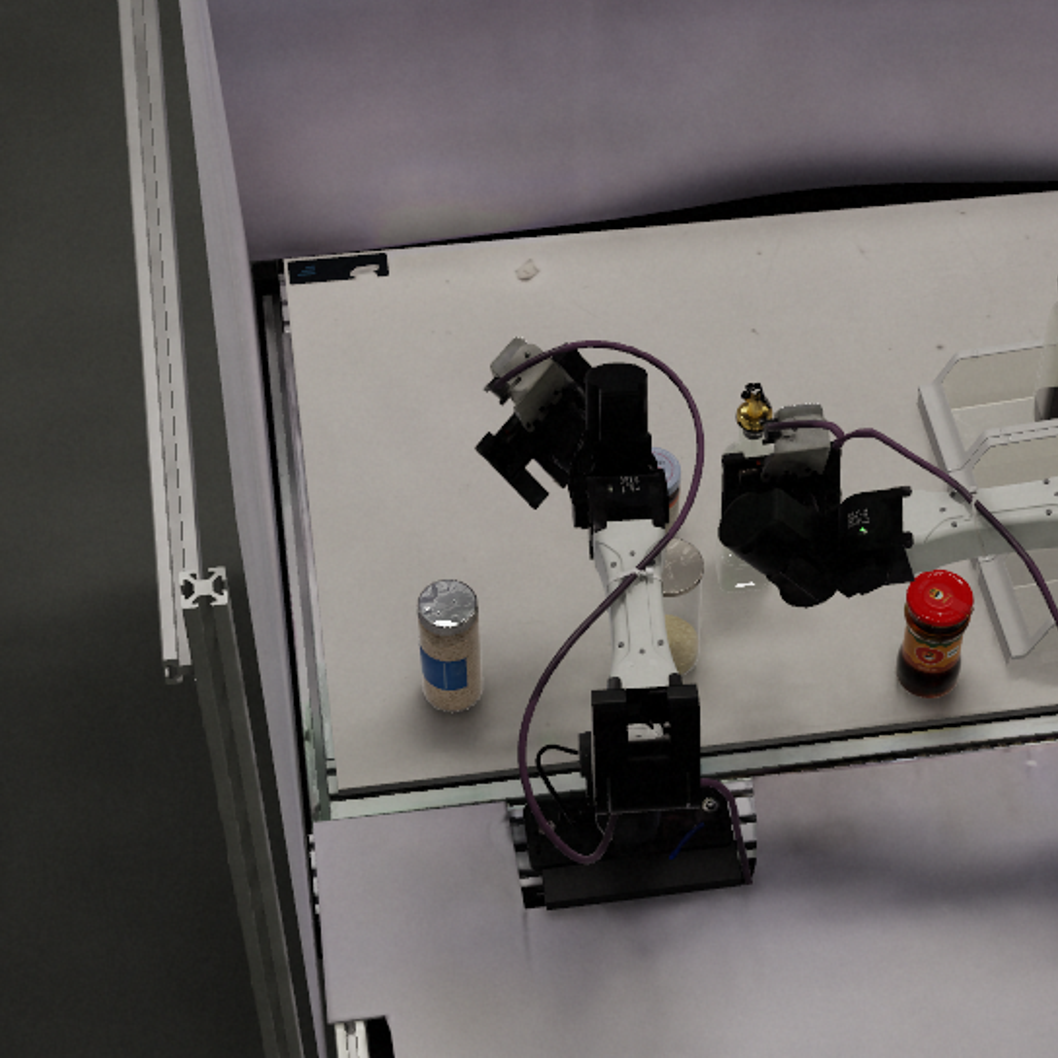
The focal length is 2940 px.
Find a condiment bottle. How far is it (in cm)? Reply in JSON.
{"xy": [452, 685], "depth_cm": 293.1}
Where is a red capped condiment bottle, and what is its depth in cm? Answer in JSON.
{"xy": [930, 660], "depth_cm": 295.9}
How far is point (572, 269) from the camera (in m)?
3.342
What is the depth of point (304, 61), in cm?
311.4
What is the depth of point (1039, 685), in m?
3.028
